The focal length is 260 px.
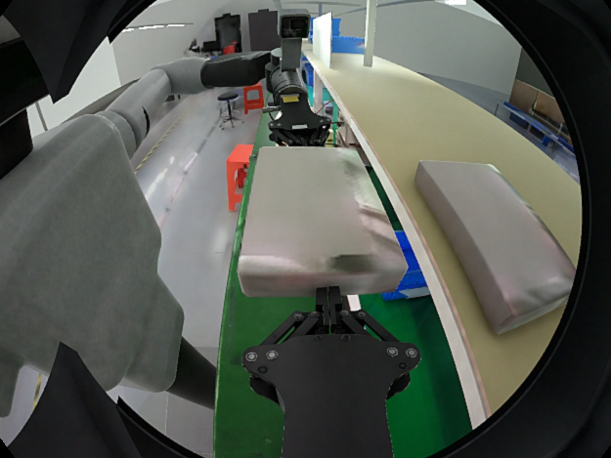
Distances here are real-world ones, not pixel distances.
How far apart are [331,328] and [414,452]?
484 mm

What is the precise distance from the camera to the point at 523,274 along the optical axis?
14.6cm

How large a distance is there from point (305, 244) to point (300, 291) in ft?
0.11

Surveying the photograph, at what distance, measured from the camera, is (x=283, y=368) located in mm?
109

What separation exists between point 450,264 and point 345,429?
0.16 metres

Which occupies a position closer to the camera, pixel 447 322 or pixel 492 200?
pixel 447 322

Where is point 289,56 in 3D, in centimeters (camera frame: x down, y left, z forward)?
(-26.9, 2.5, 33.7)

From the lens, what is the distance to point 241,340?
541mm

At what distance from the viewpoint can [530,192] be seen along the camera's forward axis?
0.912 ft

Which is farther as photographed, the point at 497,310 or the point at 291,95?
the point at 291,95

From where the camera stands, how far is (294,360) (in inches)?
4.45

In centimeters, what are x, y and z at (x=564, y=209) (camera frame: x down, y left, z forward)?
(-3.0, -40.2, 25.3)

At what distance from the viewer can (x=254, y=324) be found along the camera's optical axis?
22.51 inches

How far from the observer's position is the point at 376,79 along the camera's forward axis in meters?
0.74

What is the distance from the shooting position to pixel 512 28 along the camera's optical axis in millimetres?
8

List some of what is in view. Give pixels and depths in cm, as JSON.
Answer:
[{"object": "pale grey box", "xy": [302, 204], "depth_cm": 21.5}, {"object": "pale rectangular box", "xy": [497, 242], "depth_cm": 17.0}]

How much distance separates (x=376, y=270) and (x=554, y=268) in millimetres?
170
